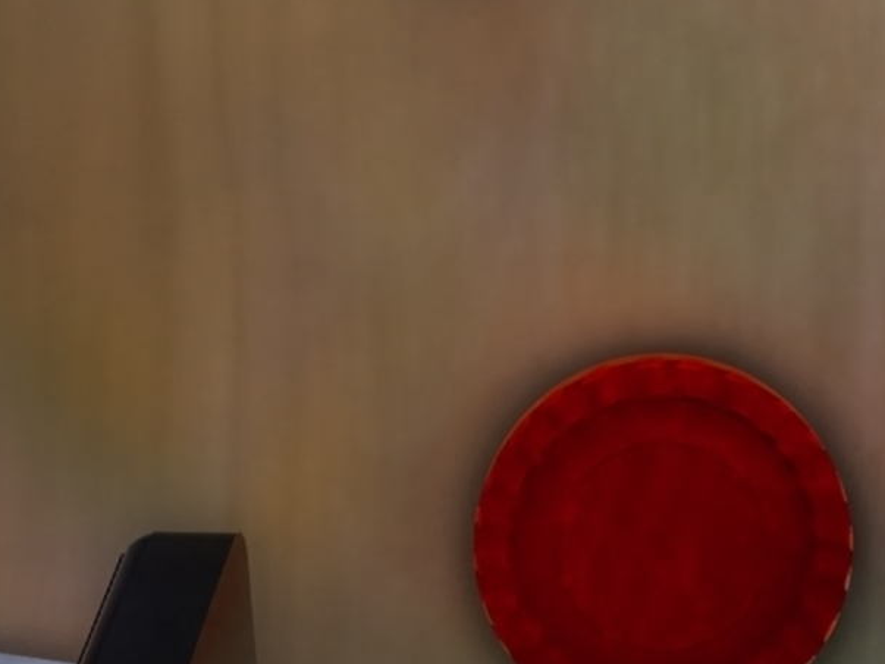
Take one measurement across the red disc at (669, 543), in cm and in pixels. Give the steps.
Actual size ≈ 3.2 cm
Endpoints: (474, 543), (852, 543)
Apparent size = 852 − 474 = 378 px
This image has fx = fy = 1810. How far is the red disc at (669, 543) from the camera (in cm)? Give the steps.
Depth = focal length × actual size ÷ apparent size = 1810 × 3.2 ÷ 378 = 15.3 cm
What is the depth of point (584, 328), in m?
0.16
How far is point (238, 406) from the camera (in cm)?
15.8
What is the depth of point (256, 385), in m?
0.16
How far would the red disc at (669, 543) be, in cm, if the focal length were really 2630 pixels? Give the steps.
Depth = focal length × actual size ÷ apparent size = 2630 × 3.2 ÷ 378 = 22.3 cm
